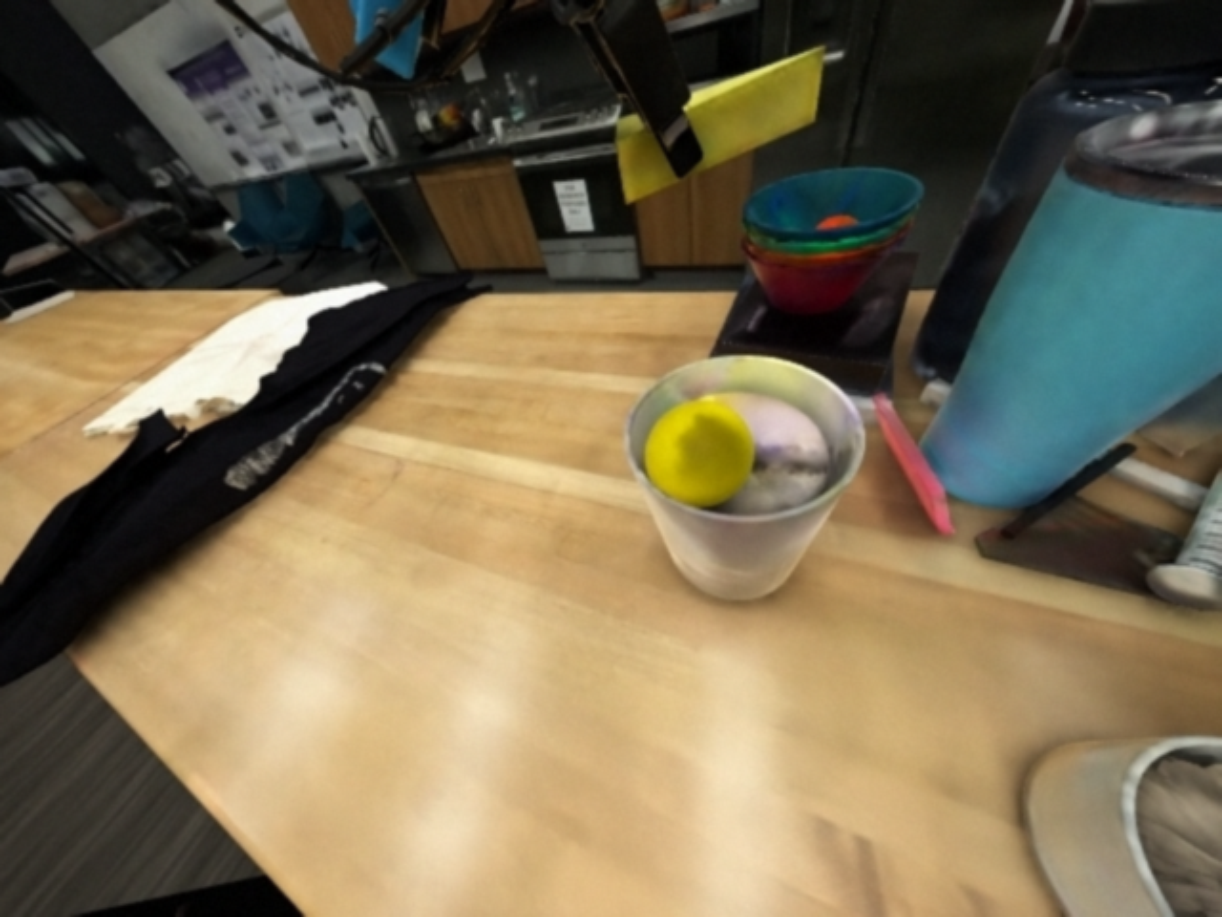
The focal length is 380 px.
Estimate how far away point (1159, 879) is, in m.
0.12
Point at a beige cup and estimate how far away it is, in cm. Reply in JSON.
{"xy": [715, 566], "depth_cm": 18.8}
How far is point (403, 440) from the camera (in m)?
0.42
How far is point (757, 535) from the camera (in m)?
0.15
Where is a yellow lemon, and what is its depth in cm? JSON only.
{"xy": [715, 446], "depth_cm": 13.7}
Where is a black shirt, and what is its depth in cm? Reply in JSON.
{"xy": [67, 554], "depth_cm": 36.8}
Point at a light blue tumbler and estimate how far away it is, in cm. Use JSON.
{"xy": [1043, 402], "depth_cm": 18.1}
